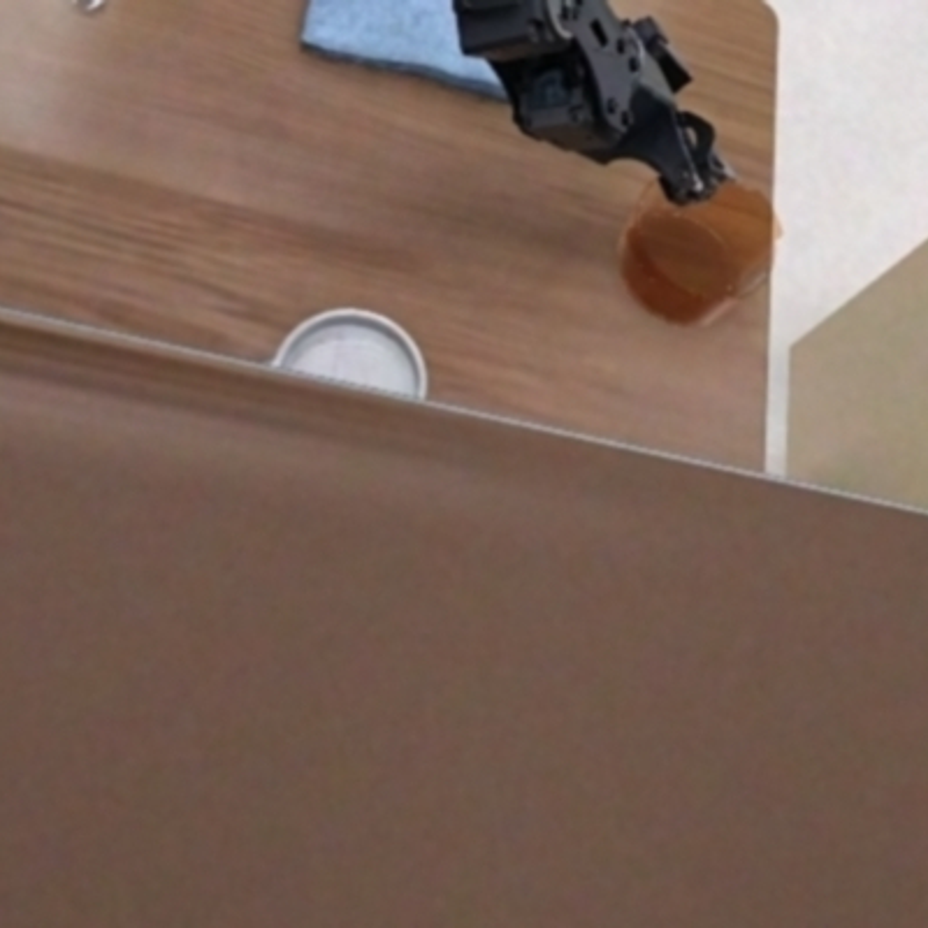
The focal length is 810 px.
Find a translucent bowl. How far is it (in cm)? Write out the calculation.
Position in the image: (662, 244)
Endpoints: (627, 222), (767, 279)
Apparent size = sqrt((767 - 627)^2 + (279 - 222)^2) = 151 px
Actual size: about 8.4 cm
Depth = focal length * actual size / apparent size = 810 * 8.4 / 151 = 45.1 cm
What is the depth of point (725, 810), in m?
0.293
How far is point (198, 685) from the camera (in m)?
0.261
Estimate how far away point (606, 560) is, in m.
0.309
